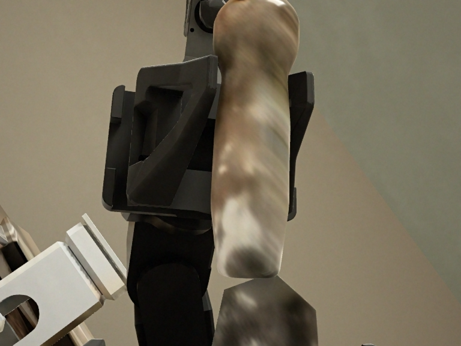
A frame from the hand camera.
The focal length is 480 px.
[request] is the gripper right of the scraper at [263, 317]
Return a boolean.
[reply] false
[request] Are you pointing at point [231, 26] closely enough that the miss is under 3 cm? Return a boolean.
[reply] false
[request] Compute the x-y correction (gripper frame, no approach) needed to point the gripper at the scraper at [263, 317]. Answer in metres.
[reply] 0.010 m right, then 0.034 m down
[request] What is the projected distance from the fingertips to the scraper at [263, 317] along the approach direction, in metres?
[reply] roughly 0.056 m
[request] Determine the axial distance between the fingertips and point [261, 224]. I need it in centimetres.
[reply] roughly 5.8 cm
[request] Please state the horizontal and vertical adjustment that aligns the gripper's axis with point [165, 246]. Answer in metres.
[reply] 0.048 m left, then 0.092 m down
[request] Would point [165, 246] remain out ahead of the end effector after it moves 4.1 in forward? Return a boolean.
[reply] true
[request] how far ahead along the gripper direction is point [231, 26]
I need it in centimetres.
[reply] roughly 9.3 cm
